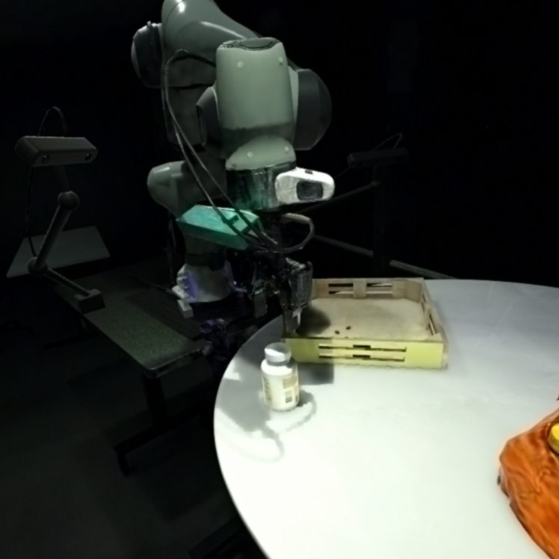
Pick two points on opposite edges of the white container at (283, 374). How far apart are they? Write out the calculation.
Real size ≈ 5.4 cm
Opposite edges: (263, 385), (298, 383)
Apparent size = √((298 - 263)² + (385 - 383)²) = 35 px
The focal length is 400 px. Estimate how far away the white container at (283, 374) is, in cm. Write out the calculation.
Distance from the camera = focal length · real size / apparent size = 400 · 5.4 / 35 = 61.7 cm
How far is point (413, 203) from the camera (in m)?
1.633
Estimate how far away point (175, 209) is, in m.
1.078
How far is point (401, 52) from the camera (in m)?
1.391
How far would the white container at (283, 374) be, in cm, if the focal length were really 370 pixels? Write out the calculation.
Distance from the camera = focal length · real size / apparent size = 370 · 5.4 / 35 = 57.1 cm
